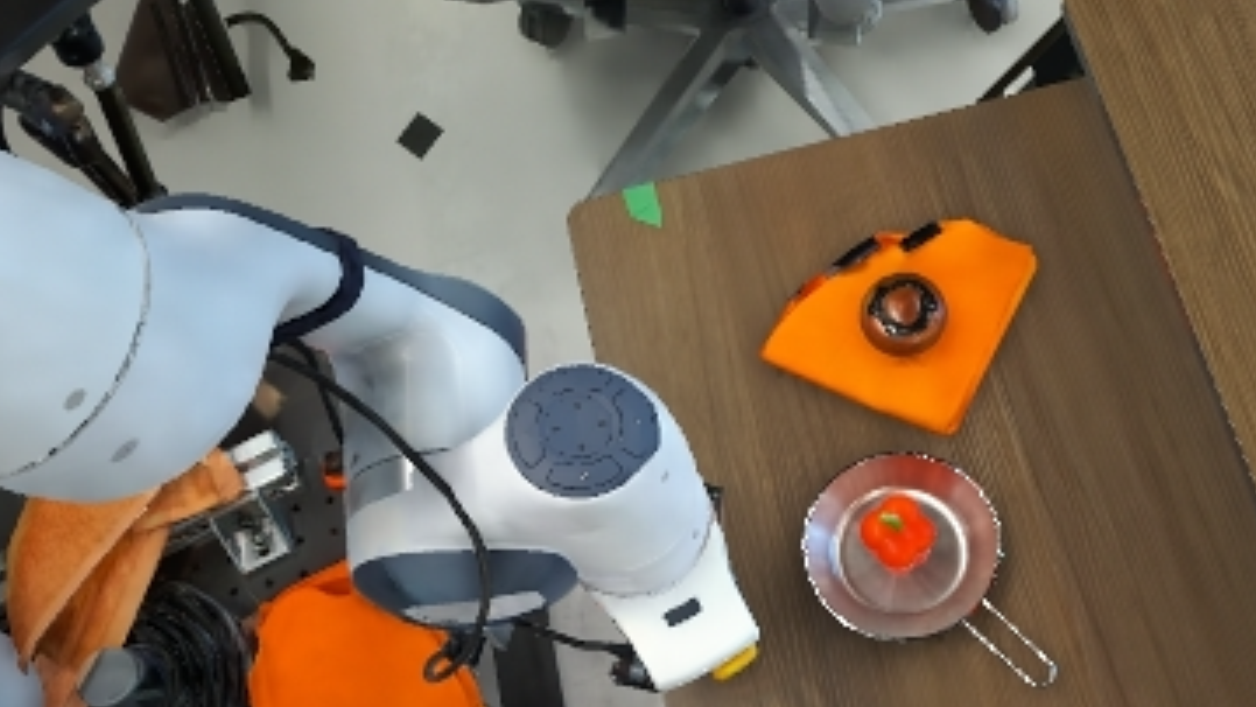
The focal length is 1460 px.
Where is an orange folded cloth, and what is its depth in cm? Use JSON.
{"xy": [960, 264], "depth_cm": 110.6}
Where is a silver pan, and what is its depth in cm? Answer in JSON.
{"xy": [953, 516], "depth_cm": 104.0}
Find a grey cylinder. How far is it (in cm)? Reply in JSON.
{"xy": [138, 698], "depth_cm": 95.5}
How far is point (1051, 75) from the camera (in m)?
1.194
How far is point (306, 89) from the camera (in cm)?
211.5
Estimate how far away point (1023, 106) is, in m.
1.178
